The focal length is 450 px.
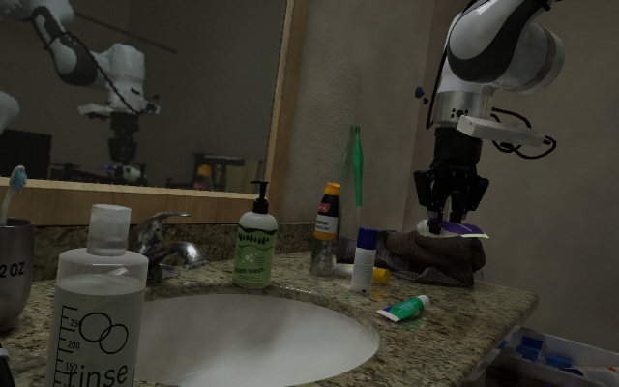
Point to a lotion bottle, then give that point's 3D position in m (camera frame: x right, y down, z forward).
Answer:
(368,243), at (0.107, 0.091, 0.825)

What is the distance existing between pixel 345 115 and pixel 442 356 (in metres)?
0.890

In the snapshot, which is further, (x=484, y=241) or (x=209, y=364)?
(x=484, y=241)

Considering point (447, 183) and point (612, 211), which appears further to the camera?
point (612, 211)

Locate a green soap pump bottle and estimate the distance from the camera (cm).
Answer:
(250, 226), 76.2 cm

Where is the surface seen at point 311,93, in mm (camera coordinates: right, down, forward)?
(6, -263, 1182)

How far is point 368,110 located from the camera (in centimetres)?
145.6

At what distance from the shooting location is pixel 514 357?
81.5 centimetres

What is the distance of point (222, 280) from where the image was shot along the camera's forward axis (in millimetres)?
796

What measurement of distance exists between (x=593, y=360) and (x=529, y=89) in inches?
25.14

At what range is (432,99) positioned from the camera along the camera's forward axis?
709 mm

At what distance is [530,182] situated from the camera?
2101 mm

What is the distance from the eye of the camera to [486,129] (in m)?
0.628

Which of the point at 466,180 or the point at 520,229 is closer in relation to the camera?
the point at 466,180

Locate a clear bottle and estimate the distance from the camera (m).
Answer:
(96, 295), 0.291 m

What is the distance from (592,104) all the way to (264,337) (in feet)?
6.191

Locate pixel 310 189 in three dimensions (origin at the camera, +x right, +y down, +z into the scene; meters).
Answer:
(0.004, -0.012, 1.237)

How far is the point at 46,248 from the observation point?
25.71 inches

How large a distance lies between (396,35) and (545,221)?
1.150m

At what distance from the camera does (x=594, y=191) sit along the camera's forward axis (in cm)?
196.0
